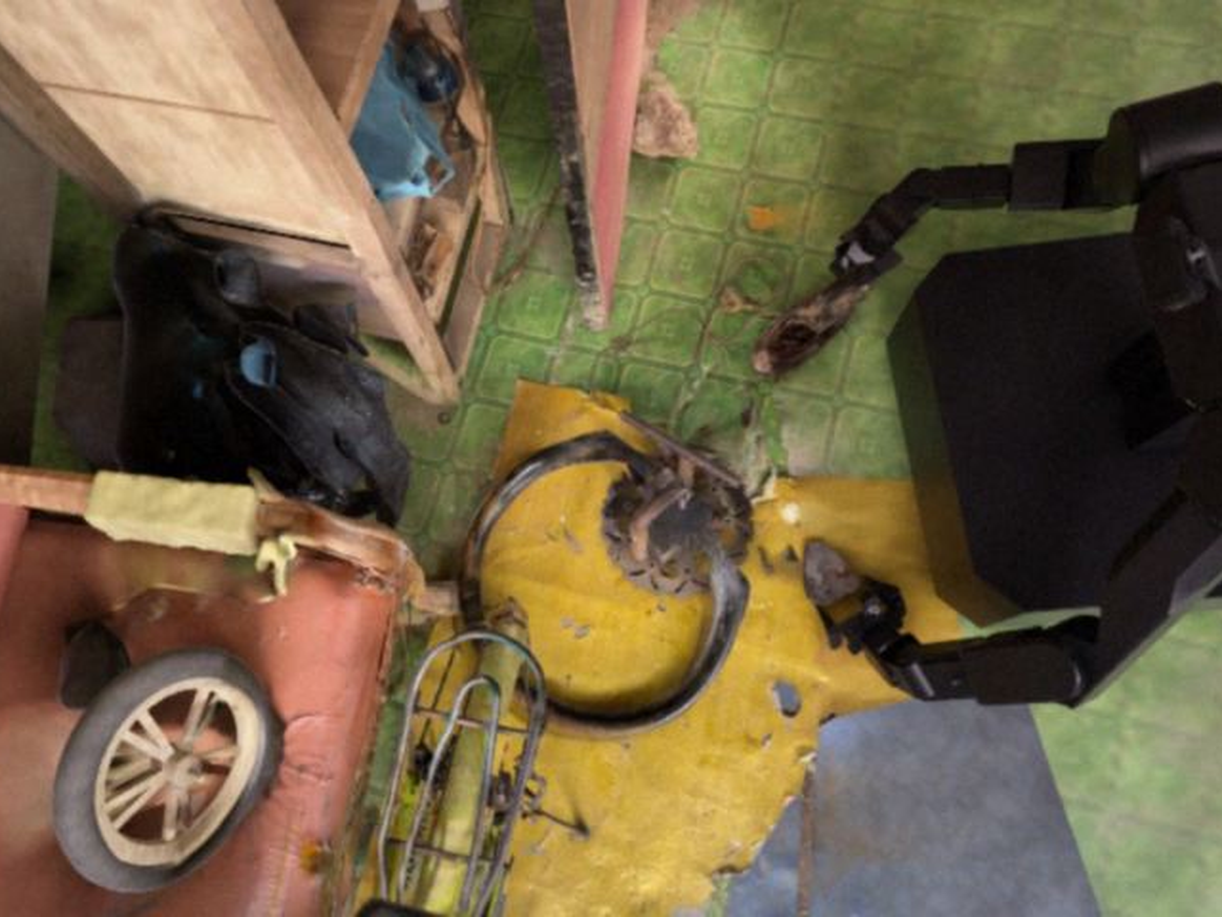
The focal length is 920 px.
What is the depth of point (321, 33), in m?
1.121
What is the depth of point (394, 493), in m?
1.428
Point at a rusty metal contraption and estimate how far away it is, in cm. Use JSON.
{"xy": [652, 537], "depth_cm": 160.4}
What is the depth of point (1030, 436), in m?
1.452
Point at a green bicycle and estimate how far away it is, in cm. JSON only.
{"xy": [459, 788], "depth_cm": 111.0}
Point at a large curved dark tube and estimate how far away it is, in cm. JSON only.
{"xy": [724, 621], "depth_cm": 155.9}
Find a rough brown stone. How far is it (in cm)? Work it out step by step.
Location: (657, 121)
Edges: (666, 90), (666, 156)
Size in pixels = 156 - 90 = 66 px
Actual size ≈ 14.6 cm
Distance from the camera = focal length · actual size / size in pixels = 920 · 14.6 / 66 = 203.5 cm
